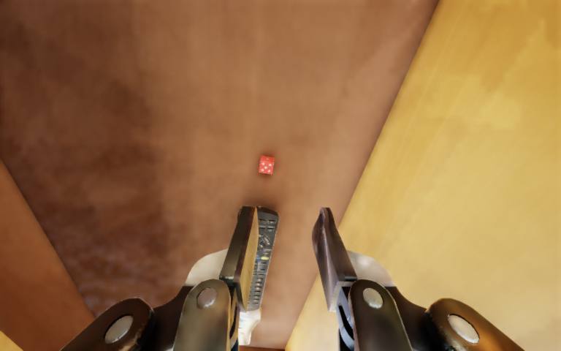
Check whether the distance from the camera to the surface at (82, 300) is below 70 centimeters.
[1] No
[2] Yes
[2]
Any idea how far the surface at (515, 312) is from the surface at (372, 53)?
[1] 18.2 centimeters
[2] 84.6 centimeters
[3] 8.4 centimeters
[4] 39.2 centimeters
[1]
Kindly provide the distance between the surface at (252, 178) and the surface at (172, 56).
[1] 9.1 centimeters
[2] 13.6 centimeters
[2]
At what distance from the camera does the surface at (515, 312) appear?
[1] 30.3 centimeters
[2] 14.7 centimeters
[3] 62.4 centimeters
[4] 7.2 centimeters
[4]
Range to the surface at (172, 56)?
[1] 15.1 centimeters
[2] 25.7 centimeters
[1]
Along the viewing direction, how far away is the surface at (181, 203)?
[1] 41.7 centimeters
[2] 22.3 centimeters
[2]
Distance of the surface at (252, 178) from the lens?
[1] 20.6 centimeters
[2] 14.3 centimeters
[1]
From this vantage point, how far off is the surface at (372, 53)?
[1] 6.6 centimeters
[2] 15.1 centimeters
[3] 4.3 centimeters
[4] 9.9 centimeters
[2]
